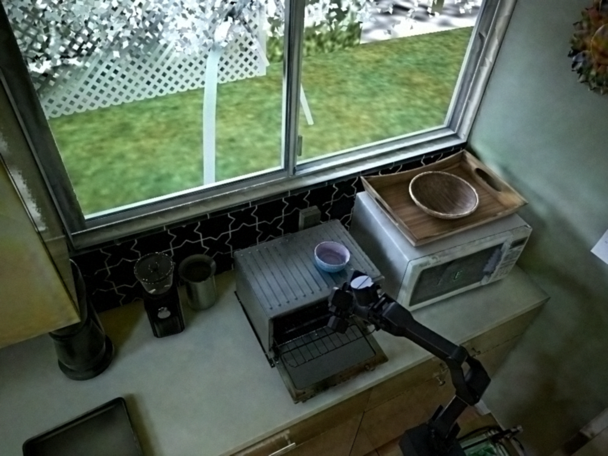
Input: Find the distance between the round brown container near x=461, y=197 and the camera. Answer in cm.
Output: 169 cm.
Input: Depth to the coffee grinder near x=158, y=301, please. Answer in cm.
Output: 149 cm.
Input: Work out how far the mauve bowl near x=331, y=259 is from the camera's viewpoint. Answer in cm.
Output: 153 cm.
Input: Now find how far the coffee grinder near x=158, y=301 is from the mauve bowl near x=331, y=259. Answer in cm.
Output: 59 cm.
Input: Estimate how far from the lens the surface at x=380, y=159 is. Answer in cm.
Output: 185 cm.
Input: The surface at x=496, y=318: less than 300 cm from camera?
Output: Yes.
